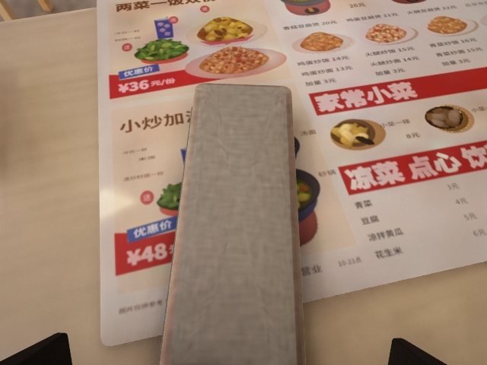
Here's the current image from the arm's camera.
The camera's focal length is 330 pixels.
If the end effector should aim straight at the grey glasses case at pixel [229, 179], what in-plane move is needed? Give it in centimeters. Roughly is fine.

left by 0 centimeters, up by 3 centimeters

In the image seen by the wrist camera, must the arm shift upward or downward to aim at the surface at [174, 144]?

up

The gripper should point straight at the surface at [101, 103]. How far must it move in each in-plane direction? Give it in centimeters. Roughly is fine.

left by 9 centimeters, up by 7 centimeters

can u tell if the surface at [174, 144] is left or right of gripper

left

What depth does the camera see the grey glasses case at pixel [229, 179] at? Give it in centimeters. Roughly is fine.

17 centimeters

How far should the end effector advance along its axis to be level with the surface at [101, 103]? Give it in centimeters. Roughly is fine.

14 centimeters

